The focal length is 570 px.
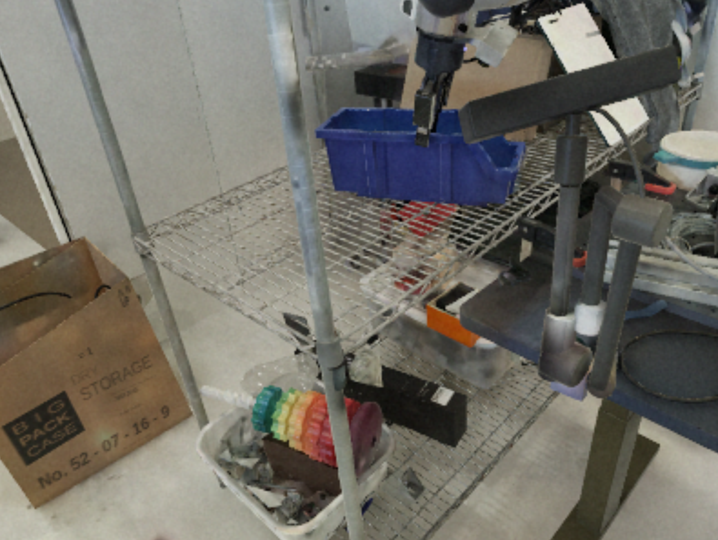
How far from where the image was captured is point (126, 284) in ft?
4.472

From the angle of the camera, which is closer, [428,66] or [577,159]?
[577,159]

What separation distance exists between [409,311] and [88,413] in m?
0.843

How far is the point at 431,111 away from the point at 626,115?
60.9 centimetres

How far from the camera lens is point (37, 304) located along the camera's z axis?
153.2cm

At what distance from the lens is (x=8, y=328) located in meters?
1.502

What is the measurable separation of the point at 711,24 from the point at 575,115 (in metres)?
1.284

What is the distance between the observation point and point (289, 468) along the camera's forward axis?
120.3 cm

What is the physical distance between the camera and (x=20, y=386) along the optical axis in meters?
1.275

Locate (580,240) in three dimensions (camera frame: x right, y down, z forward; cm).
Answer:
(30.6, -4.0, 79.2)

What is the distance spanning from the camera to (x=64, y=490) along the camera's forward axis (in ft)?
4.701

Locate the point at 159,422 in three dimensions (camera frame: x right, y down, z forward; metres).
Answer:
(-0.548, 0.419, 1.557)

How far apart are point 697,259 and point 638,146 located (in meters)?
1.239

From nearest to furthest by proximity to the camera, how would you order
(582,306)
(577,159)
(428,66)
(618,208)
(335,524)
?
1. (618,208)
2. (577,159)
3. (582,306)
4. (428,66)
5. (335,524)

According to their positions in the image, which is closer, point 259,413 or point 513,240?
point 259,413

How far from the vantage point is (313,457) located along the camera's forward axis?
1.131 m

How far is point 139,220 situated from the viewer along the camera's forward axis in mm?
1018
